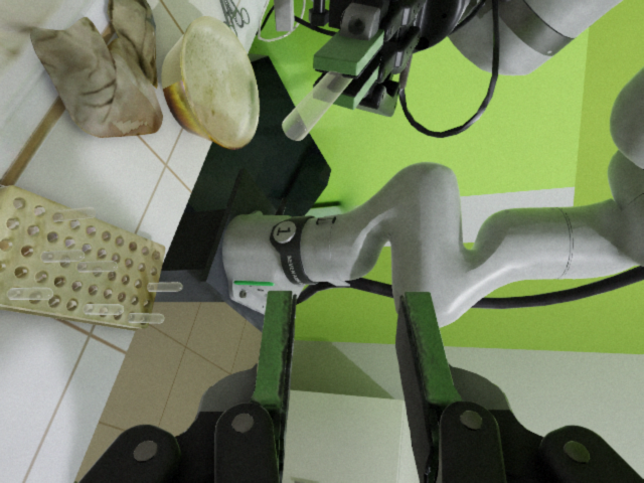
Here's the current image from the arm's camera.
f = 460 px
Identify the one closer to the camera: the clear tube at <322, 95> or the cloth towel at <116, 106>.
clear tube

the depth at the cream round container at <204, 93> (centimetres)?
69.1

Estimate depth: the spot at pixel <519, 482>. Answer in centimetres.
9.0

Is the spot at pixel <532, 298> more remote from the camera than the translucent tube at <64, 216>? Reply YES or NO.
YES.

